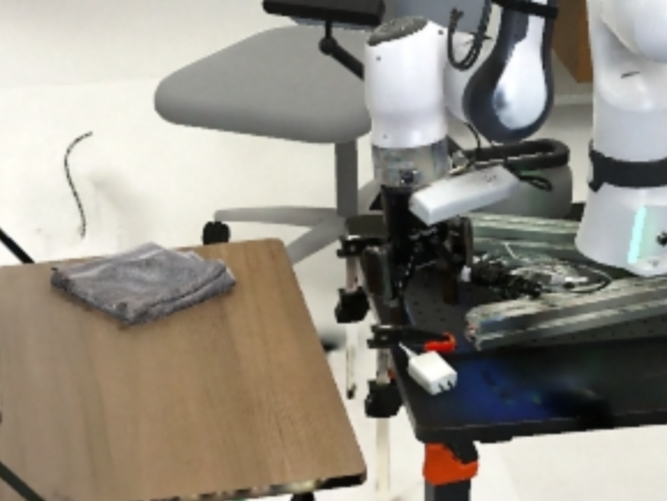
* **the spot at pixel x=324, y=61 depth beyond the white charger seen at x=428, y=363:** 1.63 m
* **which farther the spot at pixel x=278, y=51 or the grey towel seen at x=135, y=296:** the spot at pixel x=278, y=51
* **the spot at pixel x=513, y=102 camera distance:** 2.00 m
